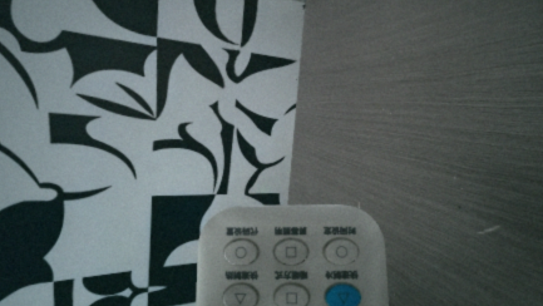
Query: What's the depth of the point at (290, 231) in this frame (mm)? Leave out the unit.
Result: 76
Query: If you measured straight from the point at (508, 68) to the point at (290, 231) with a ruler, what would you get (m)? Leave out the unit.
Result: 0.291
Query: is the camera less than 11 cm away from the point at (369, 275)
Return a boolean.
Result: true
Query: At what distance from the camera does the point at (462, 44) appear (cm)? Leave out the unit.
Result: 29.6
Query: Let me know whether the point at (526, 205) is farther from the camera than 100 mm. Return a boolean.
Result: true
